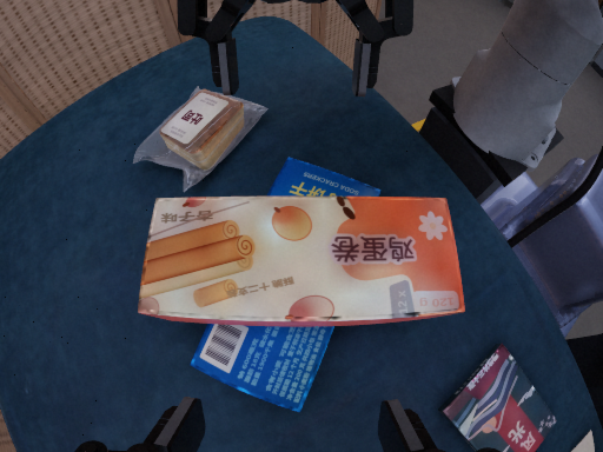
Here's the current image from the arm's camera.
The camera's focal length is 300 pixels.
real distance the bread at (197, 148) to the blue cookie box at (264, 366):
9.0 in
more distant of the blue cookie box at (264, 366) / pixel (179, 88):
pixel (179, 88)
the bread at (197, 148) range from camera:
12.0 in
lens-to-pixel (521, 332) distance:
10.3 in
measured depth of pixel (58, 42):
18.9 in
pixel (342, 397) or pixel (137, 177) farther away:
pixel (137, 177)
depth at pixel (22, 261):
11.4 in
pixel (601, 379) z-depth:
9.4 in
